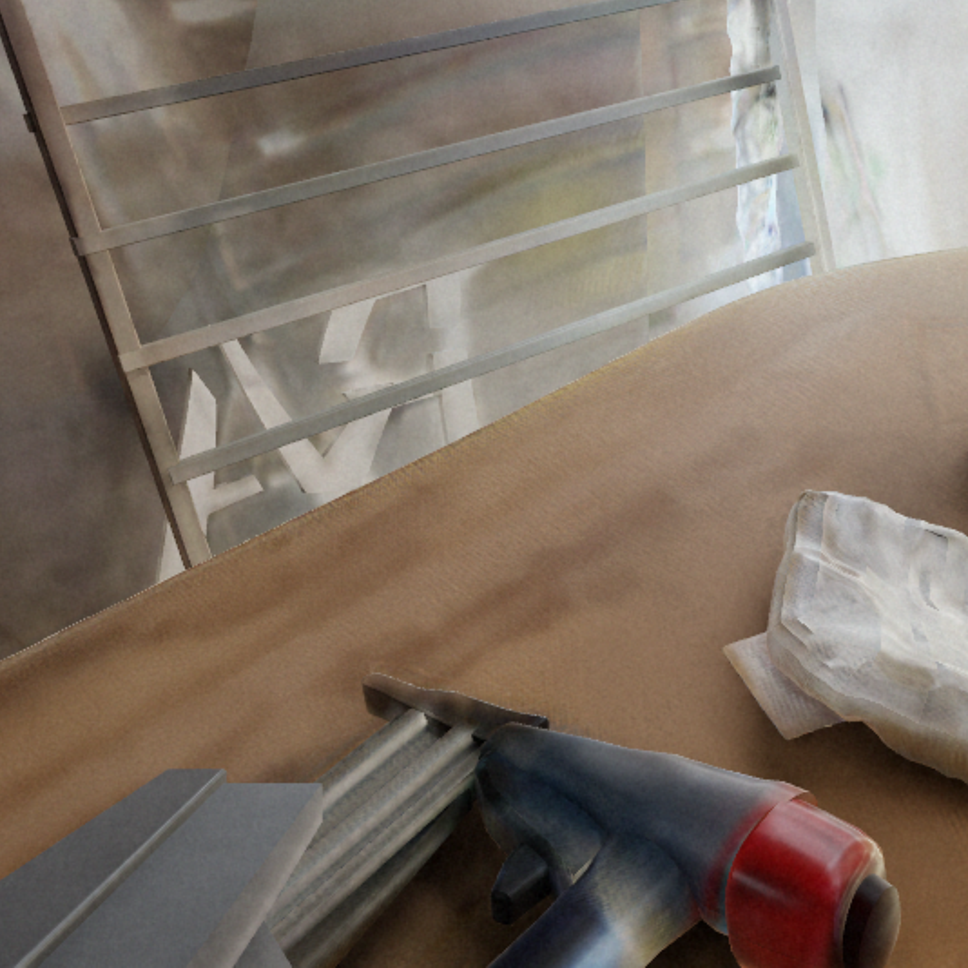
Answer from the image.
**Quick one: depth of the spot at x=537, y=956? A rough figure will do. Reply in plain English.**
The spot at x=537, y=956 is at a depth of 15 in.

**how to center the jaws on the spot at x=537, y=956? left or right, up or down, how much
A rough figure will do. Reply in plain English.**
In the plane normal to the approach direction, the tool must move to align with the spot at x=537, y=956 by 1 in left and 5 in down.

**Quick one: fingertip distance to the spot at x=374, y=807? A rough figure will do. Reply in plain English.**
The gap from the gripper tips to the spot at x=374, y=807 is around 15 in.

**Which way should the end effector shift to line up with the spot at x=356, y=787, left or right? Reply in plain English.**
To center on the spot at x=356, y=787, the arm must translate left.

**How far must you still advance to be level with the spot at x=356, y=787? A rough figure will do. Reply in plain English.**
The along-axis distance from the fingertips to the spot at x=356, y=787 works out to 14 in.

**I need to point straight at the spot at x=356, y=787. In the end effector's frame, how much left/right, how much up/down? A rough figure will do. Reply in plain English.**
The alignment correction needed for the spot at x=356, y=787 in the gripper frame is 4 in left and 4 in down.

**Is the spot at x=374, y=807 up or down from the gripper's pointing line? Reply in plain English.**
To aim directly at the spot at x=374, y=807, the end effector must shift, in its own frame, down.

